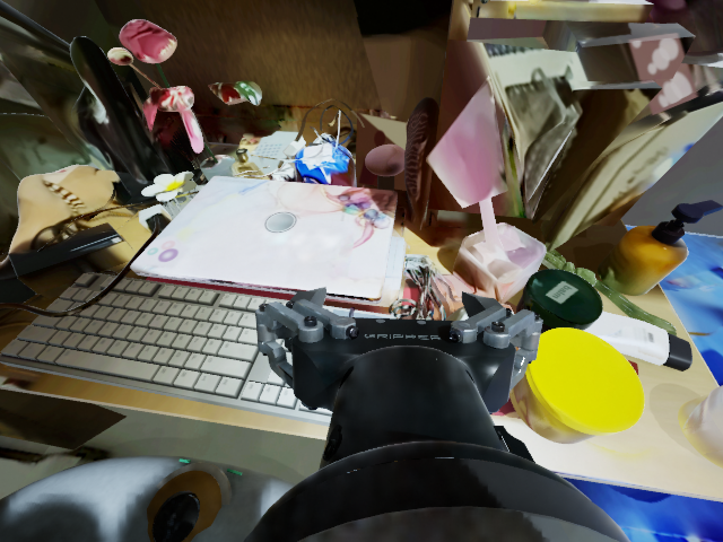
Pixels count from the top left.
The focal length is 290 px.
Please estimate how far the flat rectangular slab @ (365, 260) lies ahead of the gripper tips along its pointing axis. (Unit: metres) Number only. 0.157
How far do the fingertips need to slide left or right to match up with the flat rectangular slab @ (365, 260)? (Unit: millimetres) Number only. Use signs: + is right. -32
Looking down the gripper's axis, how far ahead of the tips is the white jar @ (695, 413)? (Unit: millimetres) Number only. 18
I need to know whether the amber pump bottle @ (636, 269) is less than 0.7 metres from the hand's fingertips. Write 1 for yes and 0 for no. 1
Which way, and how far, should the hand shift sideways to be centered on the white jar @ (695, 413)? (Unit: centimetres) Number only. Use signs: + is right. 29.9
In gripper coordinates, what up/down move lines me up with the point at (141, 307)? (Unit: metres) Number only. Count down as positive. 0.063
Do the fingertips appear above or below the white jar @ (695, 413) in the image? above
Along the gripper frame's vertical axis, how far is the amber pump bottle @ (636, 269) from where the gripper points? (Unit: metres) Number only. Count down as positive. 0.017
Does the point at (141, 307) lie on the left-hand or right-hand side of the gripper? left
